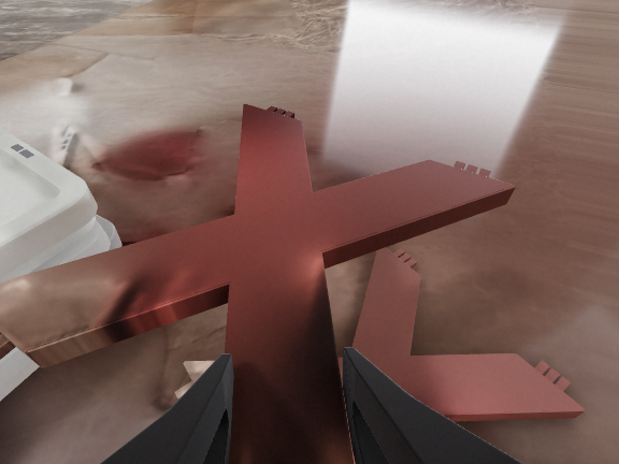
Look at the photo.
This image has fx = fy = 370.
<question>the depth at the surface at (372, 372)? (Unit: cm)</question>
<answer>8.8cm</answer>
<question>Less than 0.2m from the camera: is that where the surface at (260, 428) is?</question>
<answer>yes</answer>
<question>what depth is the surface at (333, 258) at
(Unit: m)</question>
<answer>0.149m</answer>
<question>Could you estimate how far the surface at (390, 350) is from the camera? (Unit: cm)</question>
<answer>23.0cm</answer>
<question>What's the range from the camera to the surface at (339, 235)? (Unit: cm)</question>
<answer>15.0cm</answer>
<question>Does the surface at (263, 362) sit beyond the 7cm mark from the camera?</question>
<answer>yes</answer>
